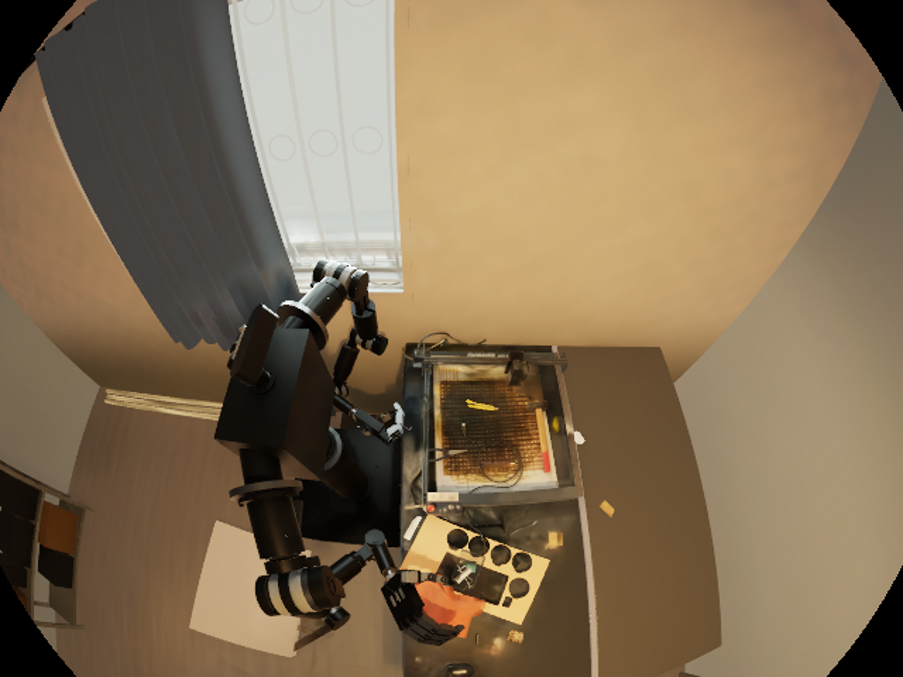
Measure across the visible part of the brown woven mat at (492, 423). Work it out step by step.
True size: about 43.7 cm
Endpoints: (434, 426), (547, 422)
Apparent size = sqrt((547 - 434)^2 + (426 - 422)^2) = 113 px
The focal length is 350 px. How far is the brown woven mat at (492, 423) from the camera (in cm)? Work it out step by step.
Distance from the camera = focal length * true size / apparent size = 350 * 43.7 / 113 = 135.4 cm
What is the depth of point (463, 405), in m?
1.327
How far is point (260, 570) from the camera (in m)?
1.408
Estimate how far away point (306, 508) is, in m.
1.389
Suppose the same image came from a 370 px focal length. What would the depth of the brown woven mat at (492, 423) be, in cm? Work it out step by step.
Distance from the camera = focal length * true size / apparent size = 370 * 43.7 / 113 = 143.1 cm
